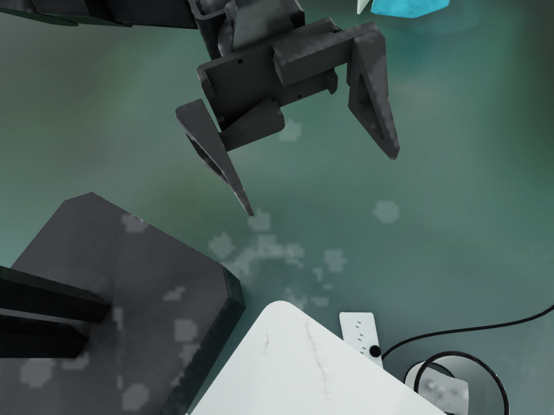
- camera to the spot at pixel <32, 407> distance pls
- Approximately 854 mm.
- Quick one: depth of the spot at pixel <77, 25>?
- It's roughly 453 mm from the lens.
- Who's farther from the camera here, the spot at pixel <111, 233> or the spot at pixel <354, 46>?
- The spot at pixel <111, 233> lies farther out.
